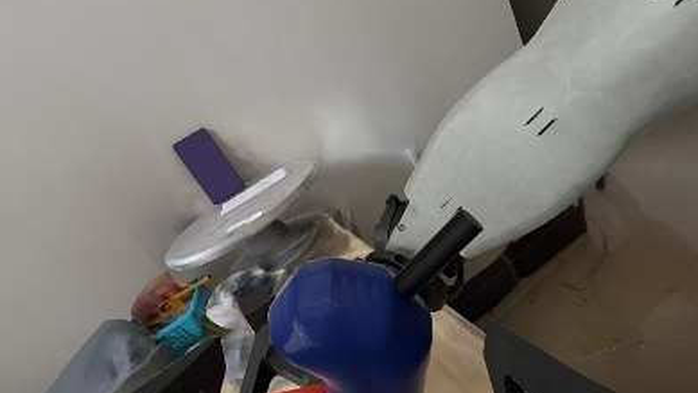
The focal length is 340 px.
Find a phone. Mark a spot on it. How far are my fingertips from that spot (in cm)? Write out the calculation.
Where the fingertips would meet: at (354, 345), depth ≈ 10.9 cm
Phone: at (216, 182), depth ≈ 80.6 cm
Forward = object depth - fingertip depth = 80.6 - 10.9 = 69.7 cm
Right of the fingertips ≈ -32.9 cm
Down from the fingertips ≈ -7.1 cm
Total distance = √(forward² + right² + down²) = √(69.7² + (-32.9)² + (-7.1)²) = 77.4 cm
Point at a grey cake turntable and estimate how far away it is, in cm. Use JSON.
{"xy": [287, 244], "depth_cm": 69.0}
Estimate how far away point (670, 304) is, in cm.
104.5
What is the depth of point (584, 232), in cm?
140.3
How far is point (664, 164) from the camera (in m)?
1.53
